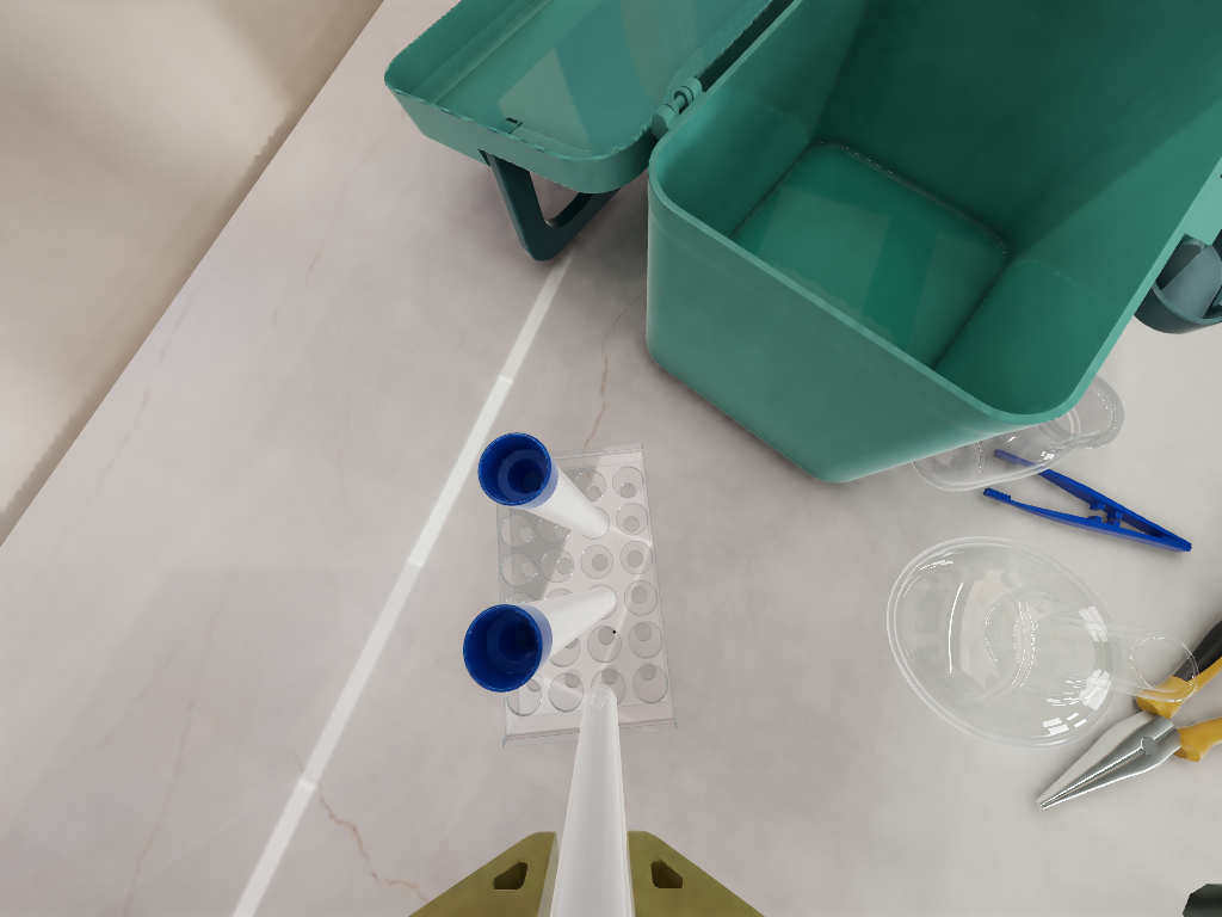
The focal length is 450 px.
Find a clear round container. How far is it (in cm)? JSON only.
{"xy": [1003, 604], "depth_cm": 18.6}
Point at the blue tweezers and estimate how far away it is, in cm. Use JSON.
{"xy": [1145, 525], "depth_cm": 23.6}
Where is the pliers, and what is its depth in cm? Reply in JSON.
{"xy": [1147, 742], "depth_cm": 20.8}
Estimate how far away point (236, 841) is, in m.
0.220
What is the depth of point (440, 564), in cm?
24.8
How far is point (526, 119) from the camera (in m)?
0.220
